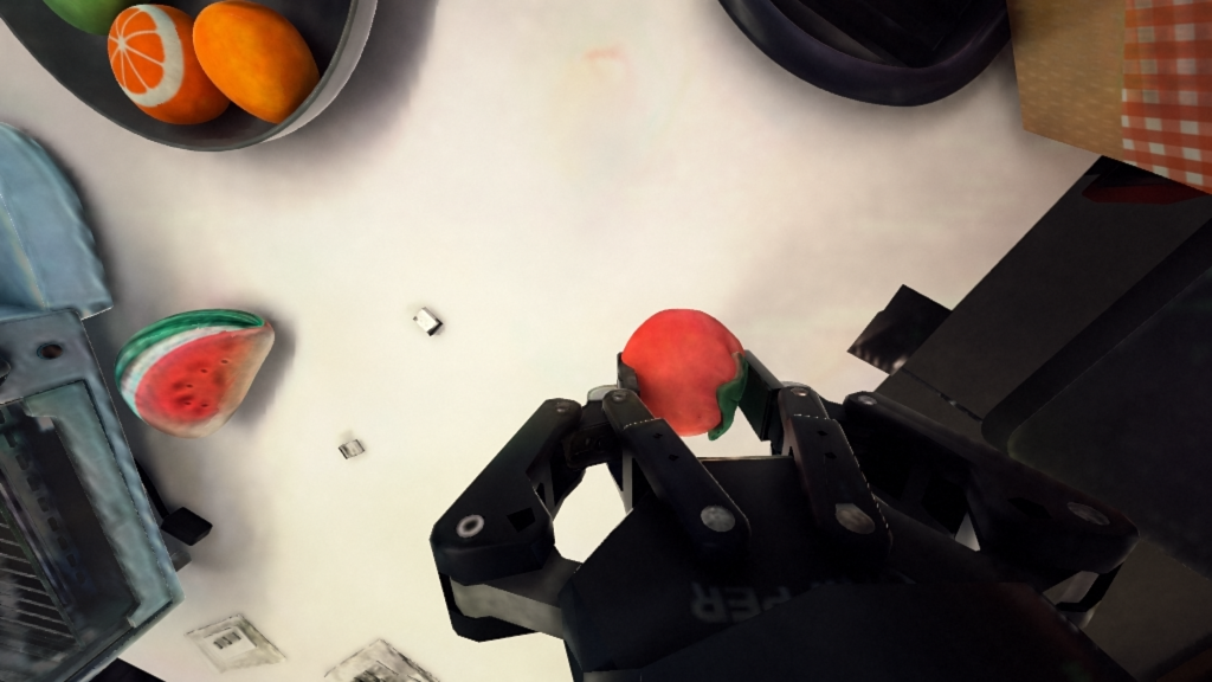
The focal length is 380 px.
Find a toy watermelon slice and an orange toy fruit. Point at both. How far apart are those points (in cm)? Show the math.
Toy watermelon slice: pixel (176, 394), depth ≈ 27.3 cm
Orange toy fruit: pixel (259, 78), depth ≈ 19.9 cm
Offset in the image plane ≈ 21.9 cm
Depth offset = 27.3 - 19.9 = 7.4 cm
Straight-line distance = √(offset in the image plane² + depth offset²) = √(21.9² + 7.4²) = 23.1 cm
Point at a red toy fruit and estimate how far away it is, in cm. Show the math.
Position in the image: (674, 364)
Opposite edges: (635, 330), (737, 406)
Span in the image = √((737 - 635)² + (406 - 330)²) = 127 px
True span ≈ 4.9 cm
Distance from the camera = focal length · true span / span in the image = 380 · 4.9 / 127 = 14.7 cm
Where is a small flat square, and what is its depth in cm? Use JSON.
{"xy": [234, 642], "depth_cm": 45.3}
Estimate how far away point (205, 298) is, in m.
0.30
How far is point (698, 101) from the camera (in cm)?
21.3
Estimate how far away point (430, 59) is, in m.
0.23
